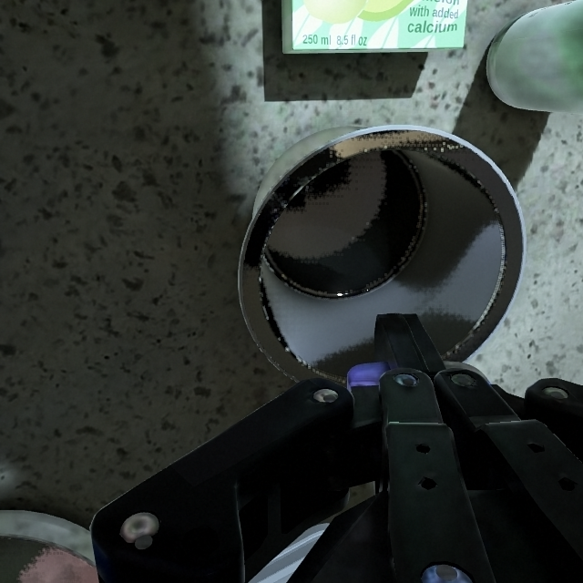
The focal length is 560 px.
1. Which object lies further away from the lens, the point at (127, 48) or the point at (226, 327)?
point at (226, 327)
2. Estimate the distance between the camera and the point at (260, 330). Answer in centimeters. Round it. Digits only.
20
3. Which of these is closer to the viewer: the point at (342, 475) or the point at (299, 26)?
point at (342, 475)
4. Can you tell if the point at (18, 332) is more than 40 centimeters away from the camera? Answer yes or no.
no
